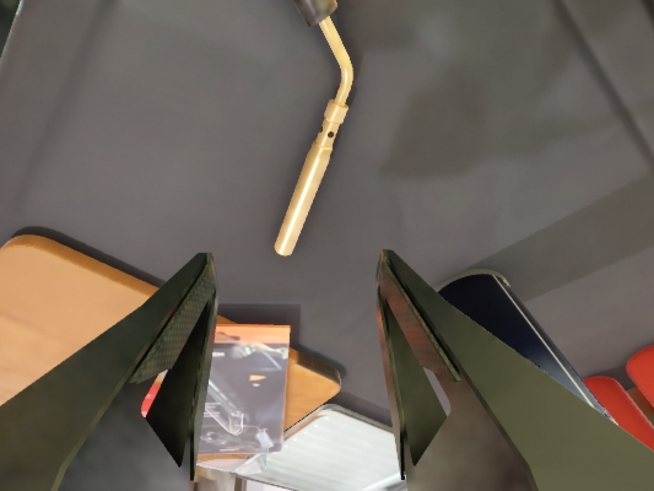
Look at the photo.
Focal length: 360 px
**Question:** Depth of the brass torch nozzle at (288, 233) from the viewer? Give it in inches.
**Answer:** I'd estimate 8.8 inches.

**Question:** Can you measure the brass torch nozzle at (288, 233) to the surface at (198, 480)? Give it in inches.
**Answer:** roughly 58.6 inches

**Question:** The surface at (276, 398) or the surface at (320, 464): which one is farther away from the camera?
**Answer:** My answer is the surface at (320, 464).

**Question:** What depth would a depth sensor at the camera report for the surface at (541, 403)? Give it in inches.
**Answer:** 2.4 inches.

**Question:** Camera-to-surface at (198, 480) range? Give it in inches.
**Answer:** Roughly 52.0 inches from the viewpoint.

